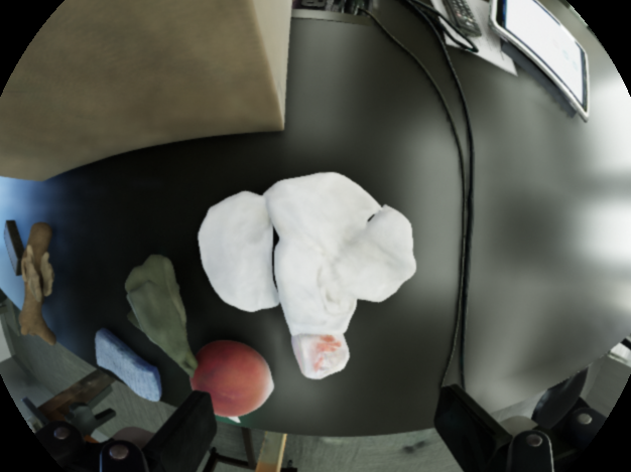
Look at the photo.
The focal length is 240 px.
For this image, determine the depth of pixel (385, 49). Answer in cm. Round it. 21 cm
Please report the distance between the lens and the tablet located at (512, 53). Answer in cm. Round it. 20 cm
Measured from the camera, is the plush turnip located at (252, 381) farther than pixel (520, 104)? no
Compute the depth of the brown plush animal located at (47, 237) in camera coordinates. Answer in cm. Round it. 20 cm
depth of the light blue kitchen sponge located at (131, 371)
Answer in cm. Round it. 21 cm
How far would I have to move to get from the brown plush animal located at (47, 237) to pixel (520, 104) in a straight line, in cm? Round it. 74 cm
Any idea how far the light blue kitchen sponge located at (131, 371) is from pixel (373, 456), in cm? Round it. 162 cm
